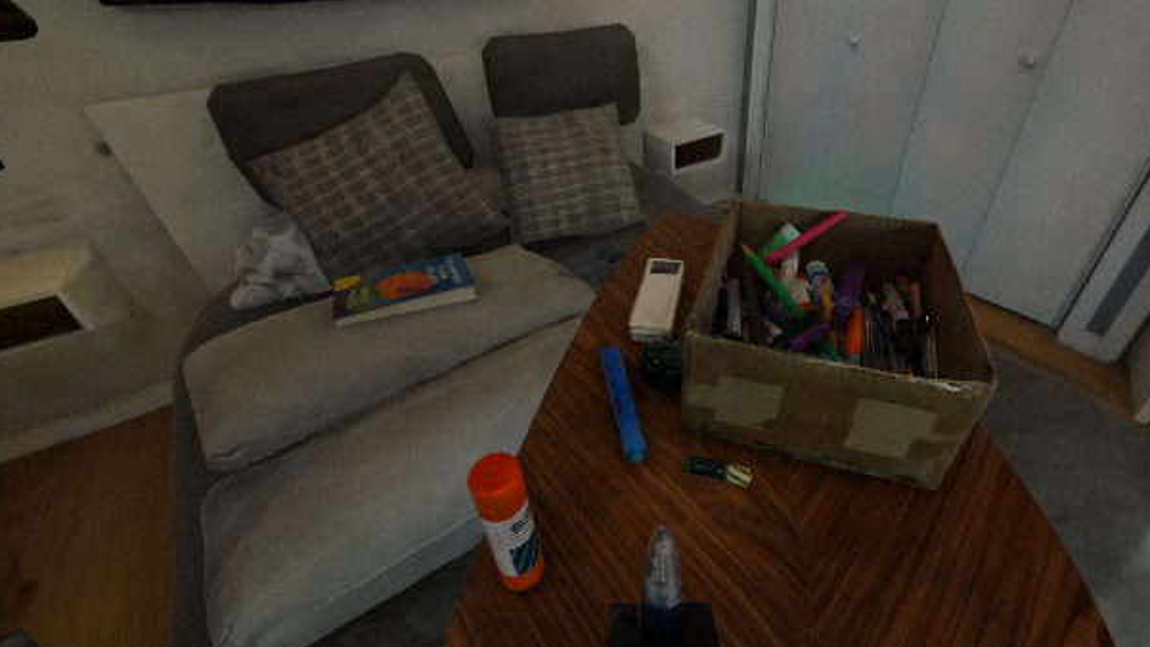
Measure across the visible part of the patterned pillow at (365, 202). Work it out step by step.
Actual size: about 46.1 cm
Edges: (308, 241), (449, 147)
Size in the image = sqrt((449 - 308)^2 + (241 - 147)^2) = 169 px
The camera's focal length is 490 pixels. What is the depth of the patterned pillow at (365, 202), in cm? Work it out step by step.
Depth = focal length * actual size / size in the image = 490 * 46.1 / 169 = 133.7 cm
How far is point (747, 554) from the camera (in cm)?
32.6
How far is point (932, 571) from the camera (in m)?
0.32
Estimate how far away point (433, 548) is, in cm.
69.7
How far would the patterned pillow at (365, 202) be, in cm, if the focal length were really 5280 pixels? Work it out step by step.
Depth = focal length * actual size / size in the image = 5280 * 46.1 / 169 = 1440.3 cm
